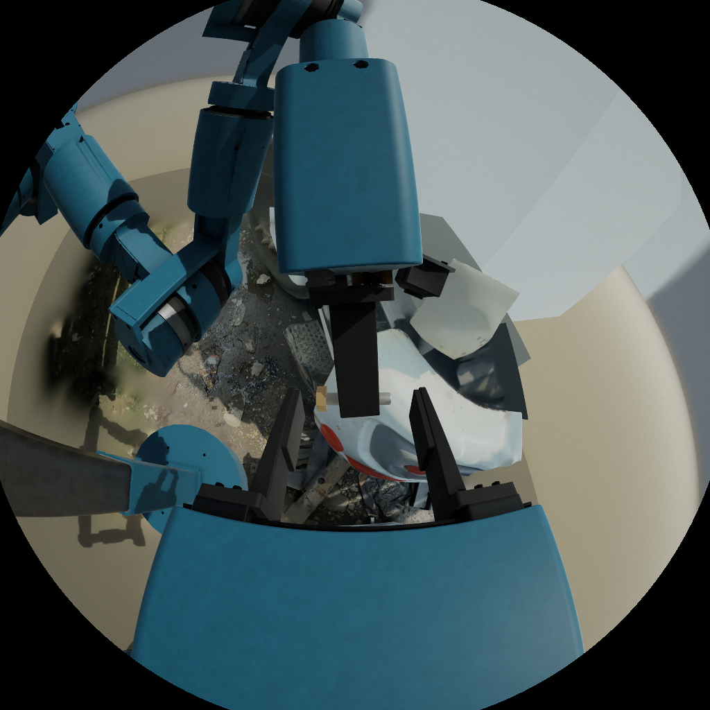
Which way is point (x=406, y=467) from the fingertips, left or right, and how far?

Measured sideways from the fingers, the position of point (x=406, y=467) is 9.6 cm to the right.

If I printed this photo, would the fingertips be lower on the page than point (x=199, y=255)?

Yes.

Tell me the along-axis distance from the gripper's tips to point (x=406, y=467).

In the pointing direction, the distance still to close between the jaws and point (x=406, y=467) is 15.5 cm.

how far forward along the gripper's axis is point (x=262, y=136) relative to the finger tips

To be level with point (x=262, y=136), the gripper must still advance 10.2 cm.

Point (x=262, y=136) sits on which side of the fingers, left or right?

Relative to the gripper, point (x=262, y=136) is on the left.

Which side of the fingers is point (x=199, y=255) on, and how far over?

Centering the tool tip on point (x=199, y=255) calls for a sideways translation of 15.2 cm to the left.

